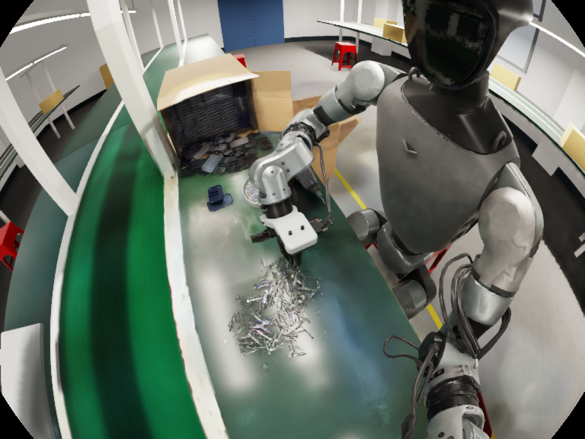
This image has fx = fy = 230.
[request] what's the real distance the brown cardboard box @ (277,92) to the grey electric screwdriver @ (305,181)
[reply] 0.317 m
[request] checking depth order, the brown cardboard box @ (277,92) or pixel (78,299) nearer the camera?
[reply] pixel (78,299)
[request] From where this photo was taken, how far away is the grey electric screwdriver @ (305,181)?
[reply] 0.588 m
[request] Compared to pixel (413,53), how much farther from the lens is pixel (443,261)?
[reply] 1.087 m
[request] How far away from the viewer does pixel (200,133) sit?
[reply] 0.727 m
